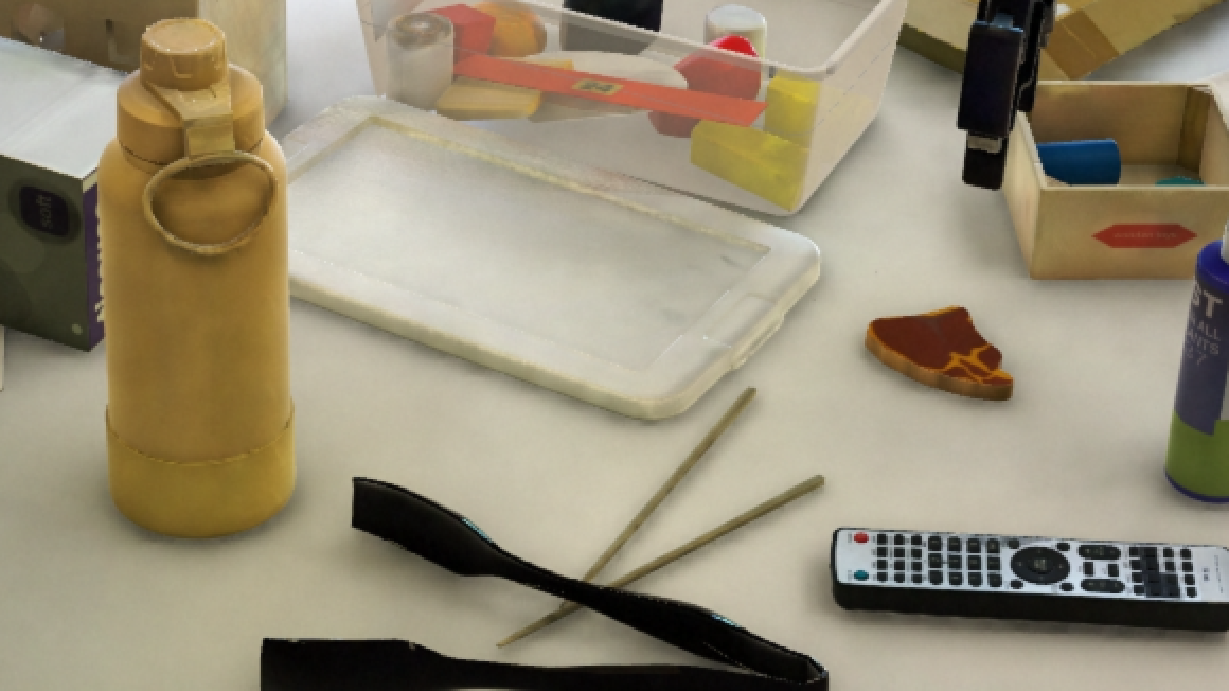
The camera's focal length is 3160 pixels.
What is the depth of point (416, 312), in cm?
176.3
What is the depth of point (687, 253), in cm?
184.5
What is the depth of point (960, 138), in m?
2.00
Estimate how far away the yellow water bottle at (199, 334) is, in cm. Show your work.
Actual size: about 8.9 cm
Edge pixels: (106, 338), (290, 332)
Size in the image = sqrt((290 - 106)^2 + (338 - 332)^2) = 184 px
Depth = focal length * actual size / size in the image = 3160 * 8.9 / 184 = 152.8 cm
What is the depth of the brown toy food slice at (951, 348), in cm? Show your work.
Actual size: about 8.0 cm
Edge pixels: (868, 323), (1001, 363)
Size in the image = sqrt((1001 - 868)^2 + (363 - 323)^2) = 139 px
Depth = focal length * actual size / size in the image = 3160 * 8.0 / 139 = 181.9 cm
